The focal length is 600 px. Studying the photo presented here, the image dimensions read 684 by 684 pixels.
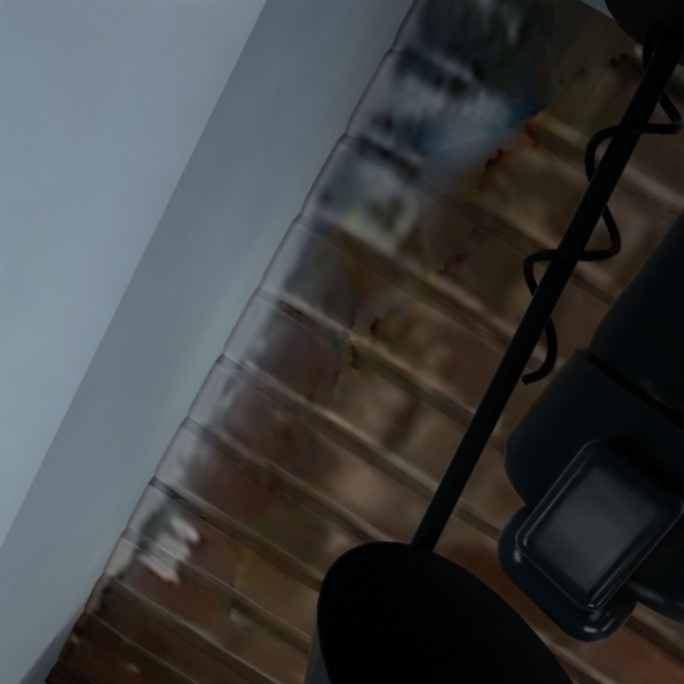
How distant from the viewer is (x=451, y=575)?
0.304m

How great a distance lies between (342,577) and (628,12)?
302mm

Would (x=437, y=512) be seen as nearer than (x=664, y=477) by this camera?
No

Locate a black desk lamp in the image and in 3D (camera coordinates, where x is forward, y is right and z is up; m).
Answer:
[415,632], at (0.303, 0.037, -0.147)

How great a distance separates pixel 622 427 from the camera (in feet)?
0.485

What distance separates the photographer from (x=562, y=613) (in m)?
0.155

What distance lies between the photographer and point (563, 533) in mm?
144

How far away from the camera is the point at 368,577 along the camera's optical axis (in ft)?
0.950

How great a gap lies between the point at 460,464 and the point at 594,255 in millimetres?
120

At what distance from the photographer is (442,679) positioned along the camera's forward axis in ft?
0.971

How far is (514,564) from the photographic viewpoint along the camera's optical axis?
0.163 metres

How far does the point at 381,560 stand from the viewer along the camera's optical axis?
0.958 feet

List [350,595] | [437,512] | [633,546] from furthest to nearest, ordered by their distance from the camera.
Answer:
[437,512] > [350,595] > [633,546]

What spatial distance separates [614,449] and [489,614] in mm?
190

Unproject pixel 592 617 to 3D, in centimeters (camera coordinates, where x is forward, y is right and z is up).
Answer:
(15.1, 6.3, -6.9)

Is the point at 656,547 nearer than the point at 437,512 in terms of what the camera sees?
Yes

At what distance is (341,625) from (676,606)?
0.576 feet

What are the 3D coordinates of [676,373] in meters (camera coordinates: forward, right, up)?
(0.142, 0.079, -0.007)
